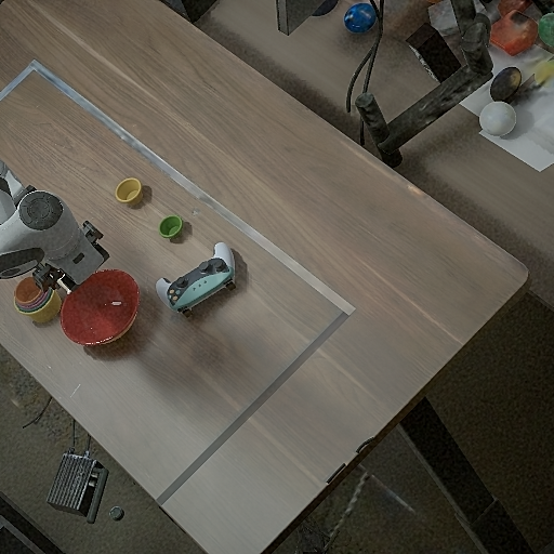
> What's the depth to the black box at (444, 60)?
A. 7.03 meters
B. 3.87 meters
B.
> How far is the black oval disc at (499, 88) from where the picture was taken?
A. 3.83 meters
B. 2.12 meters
A.
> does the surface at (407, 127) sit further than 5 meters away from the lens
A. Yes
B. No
B.
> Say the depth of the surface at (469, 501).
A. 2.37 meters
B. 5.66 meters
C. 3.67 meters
C.
